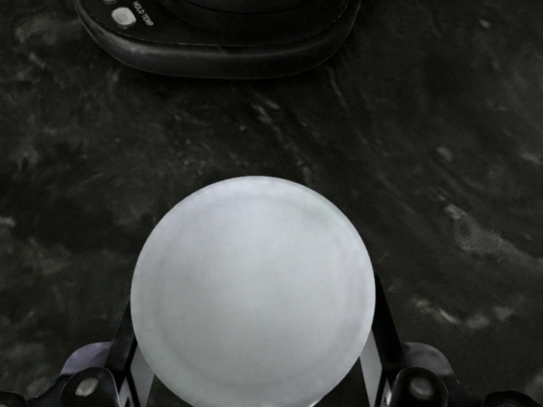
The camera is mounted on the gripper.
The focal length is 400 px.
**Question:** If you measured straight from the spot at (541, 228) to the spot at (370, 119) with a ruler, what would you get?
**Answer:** My estimate is 4.3in.

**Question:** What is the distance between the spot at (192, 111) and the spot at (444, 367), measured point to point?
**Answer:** ~7.5in

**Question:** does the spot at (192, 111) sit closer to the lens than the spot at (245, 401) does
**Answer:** No.

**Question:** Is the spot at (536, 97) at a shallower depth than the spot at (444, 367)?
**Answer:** No.

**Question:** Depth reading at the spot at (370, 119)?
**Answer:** Approximately 9.4in.

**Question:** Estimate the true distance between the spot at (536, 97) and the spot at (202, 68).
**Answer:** Around 8.0in, point to point.

